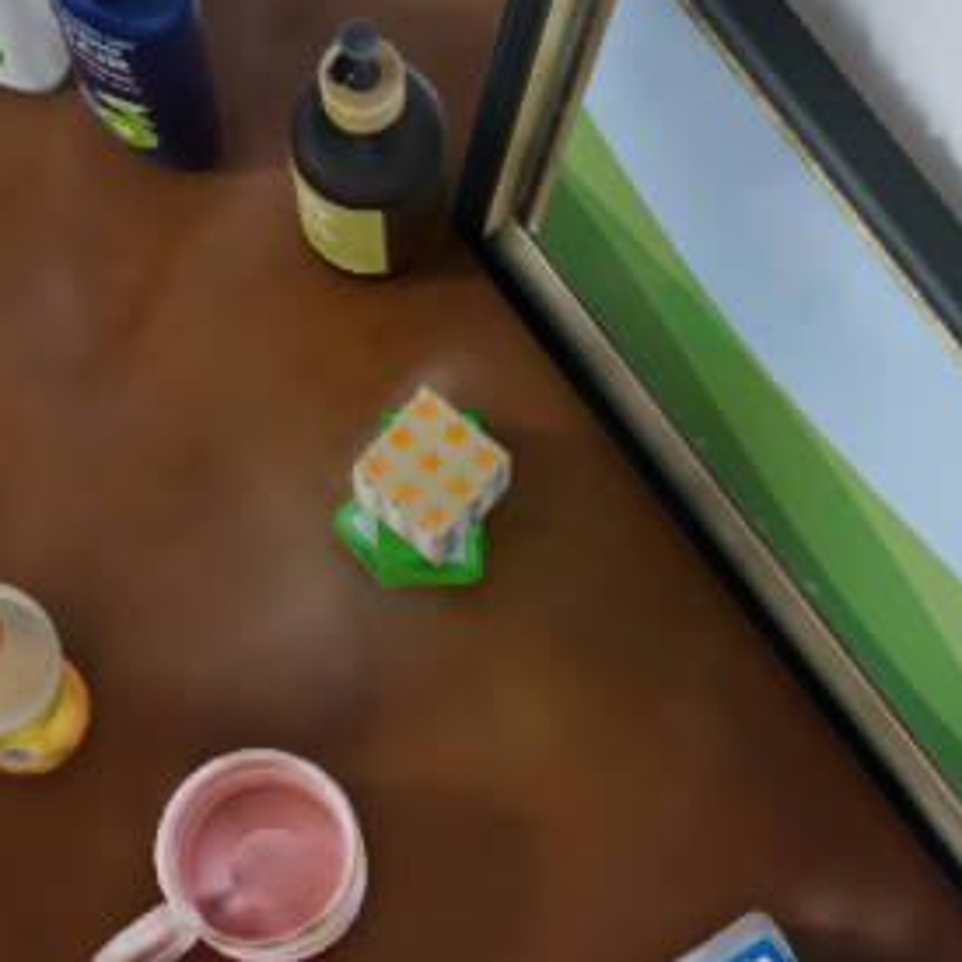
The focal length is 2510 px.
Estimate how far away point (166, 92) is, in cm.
118.9
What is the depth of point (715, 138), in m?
1.032
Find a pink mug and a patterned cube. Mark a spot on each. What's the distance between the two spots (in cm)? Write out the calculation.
Pink mug: at (288, 827), depth ≈ 124.6 cm
Patterned cube: at (446, 474), depth ≈ 118.0 cm
Difference across the image ≈ 18.3 cm
Depth difference = 124.6 − 118.0 = 6.6 cm
Straight-line distance = √(difference across the image² + depth difference²) = √(18.3² + 6.6²) = 19.5 cm
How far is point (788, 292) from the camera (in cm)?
105.7
